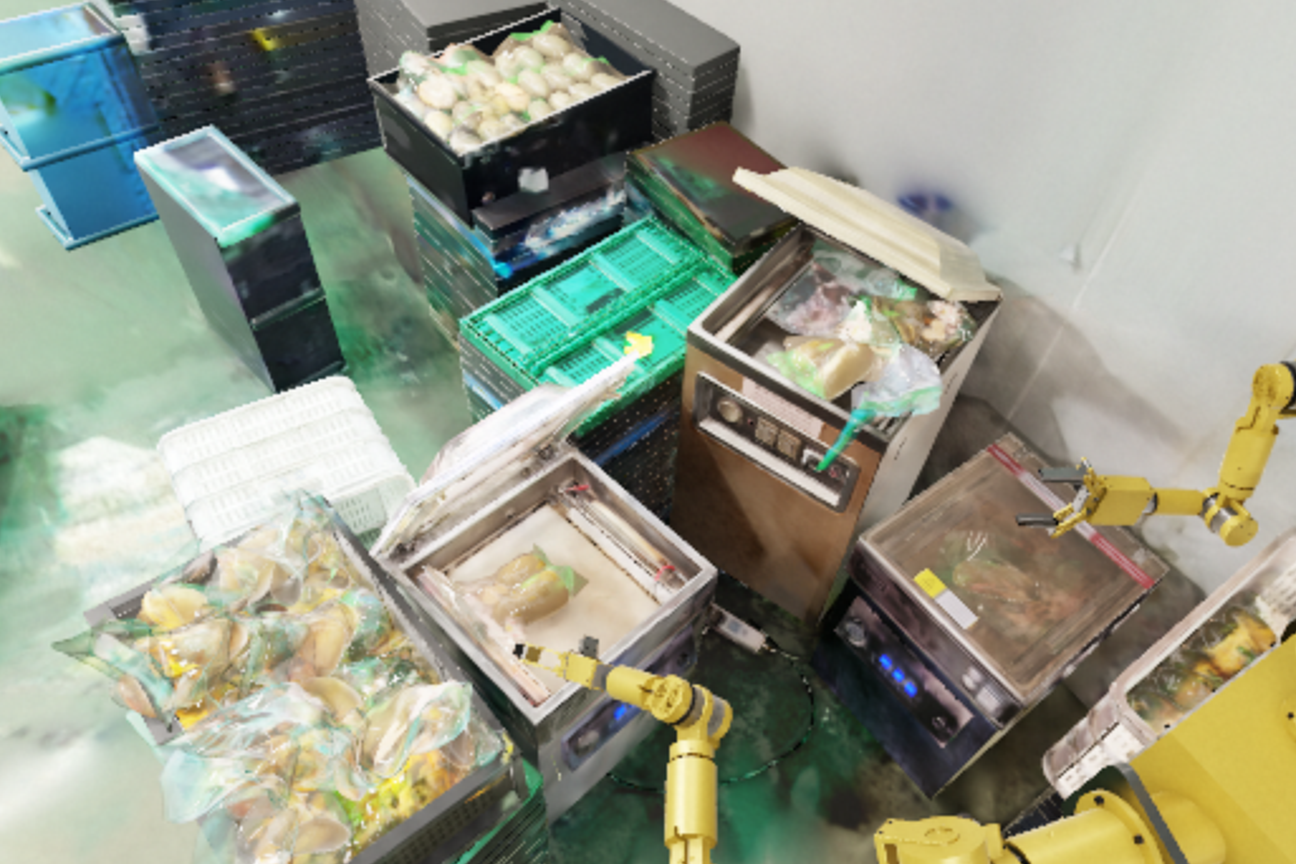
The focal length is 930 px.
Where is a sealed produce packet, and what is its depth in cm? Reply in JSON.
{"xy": [529, 589], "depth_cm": 171.0}
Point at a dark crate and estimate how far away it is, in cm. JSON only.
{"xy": [261, 274], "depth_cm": 242.4}
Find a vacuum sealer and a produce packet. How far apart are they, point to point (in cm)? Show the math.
Vacuum sealer: pixel (920, 668), depth ≈ 193.3 cm
Produce packet: pixel (837, 365), depth ≈ 186.2 cm
Difference across the image ≈ 64.5 cm
Depth difference = 193.3 − 186.2 = 7.1 cm
Distance = √(difference across the image² + depth difference²) = √(64.5² + 7.1²) = 64.9 cm
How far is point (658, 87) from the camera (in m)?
2.519
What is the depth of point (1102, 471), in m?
2.074
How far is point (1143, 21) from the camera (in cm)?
158.5
